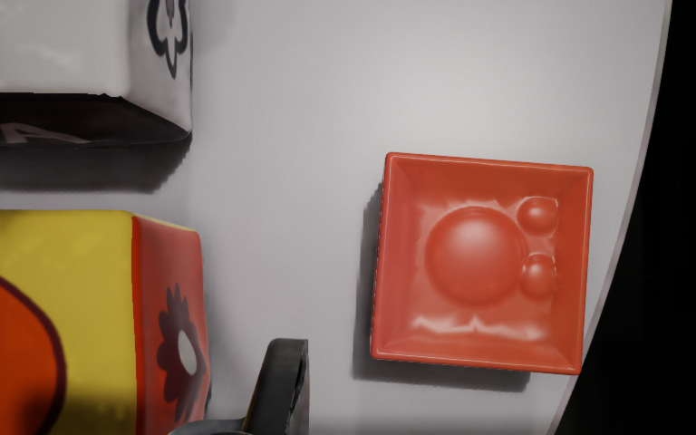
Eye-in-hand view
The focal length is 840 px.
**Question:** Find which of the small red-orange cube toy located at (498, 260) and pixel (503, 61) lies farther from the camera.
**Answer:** Pixel (503, 61).

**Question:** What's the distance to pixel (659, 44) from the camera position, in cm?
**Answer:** 26.9 centimeters.

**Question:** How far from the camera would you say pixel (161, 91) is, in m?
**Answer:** 0.220 meters.

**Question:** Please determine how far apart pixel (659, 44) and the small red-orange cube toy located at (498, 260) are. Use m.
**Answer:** 0.105 meters.

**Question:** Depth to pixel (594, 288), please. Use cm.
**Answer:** 26.5 centimeters.

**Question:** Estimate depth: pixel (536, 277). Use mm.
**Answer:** 215 millimeters.

